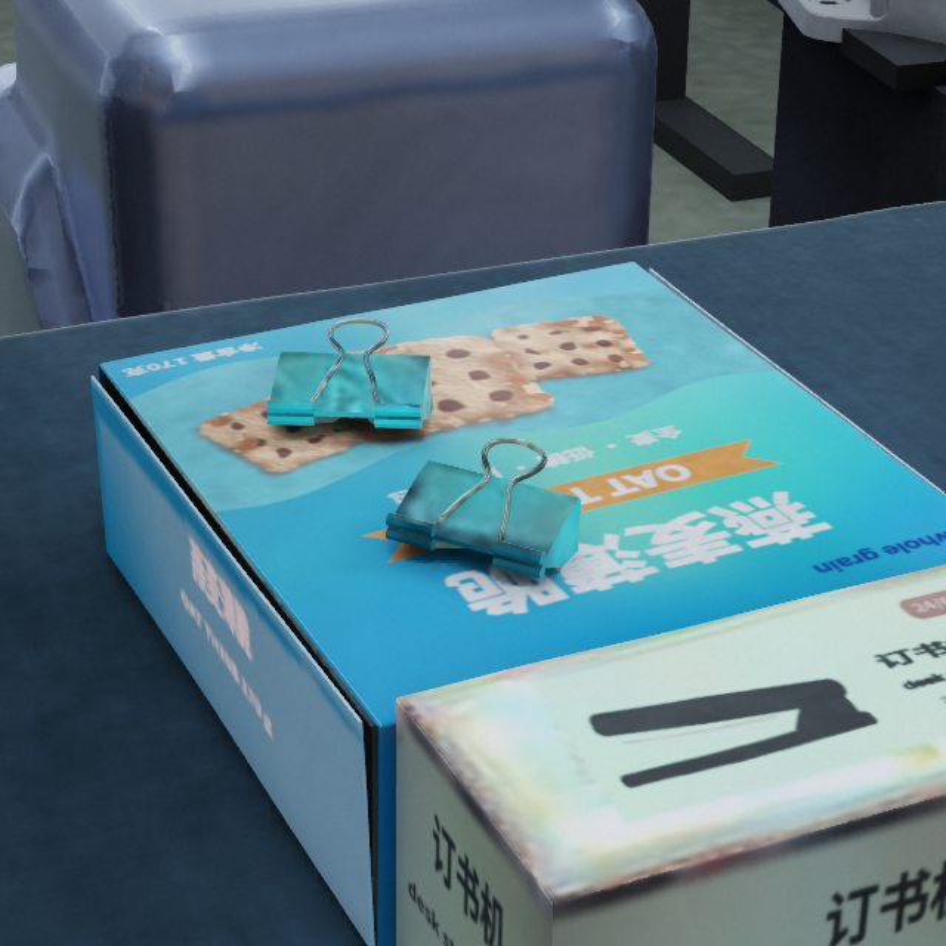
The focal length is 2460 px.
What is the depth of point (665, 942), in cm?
37.5
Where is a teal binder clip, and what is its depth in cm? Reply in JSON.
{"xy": [518, 535], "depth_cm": 45.5}
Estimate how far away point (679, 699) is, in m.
0.41
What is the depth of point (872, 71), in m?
0.89
